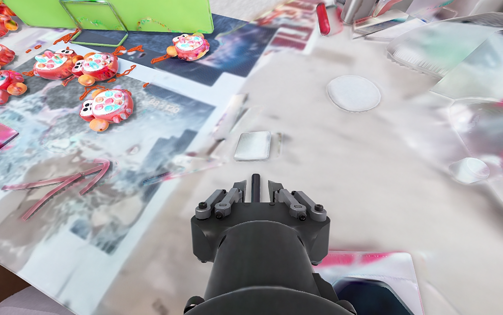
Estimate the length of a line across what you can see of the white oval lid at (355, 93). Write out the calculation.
True span ≈ 12.1 cm
Opposite edges: (327, 90), (380, 96)
Apparent span = √((380 − 327)² + (96 − 90)²) = 53 px
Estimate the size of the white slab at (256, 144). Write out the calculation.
True span ≈ 6.3 cm
Opposite edges: (236, 146), (270, 144)
Apparent span = √((270 − 236)² + (146 − 144)²) = 34 px
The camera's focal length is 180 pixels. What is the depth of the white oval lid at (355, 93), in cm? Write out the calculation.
Depth = focal length × true span ÷ apparent span = 180 × 12.1 ÷ 53 = 41.1 cm
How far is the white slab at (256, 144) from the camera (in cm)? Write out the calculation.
Depth = focal length × true span ÷ apparent span = 180 × 6.3 ÷ 34 = 33.4 cm
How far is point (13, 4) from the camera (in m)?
0.498
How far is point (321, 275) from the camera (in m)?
0.237
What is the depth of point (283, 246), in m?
0.072
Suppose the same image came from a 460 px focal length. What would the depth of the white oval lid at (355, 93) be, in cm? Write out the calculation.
Depth = focal length × true span ÷ apparent span = 460 × 12.1 ÷ 53 = 105.0 cm
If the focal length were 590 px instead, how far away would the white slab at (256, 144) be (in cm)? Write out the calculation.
Depth = focal length × true span ÷ apparent span = 590 × 6.3 ÷ 34 = 109.3 cm
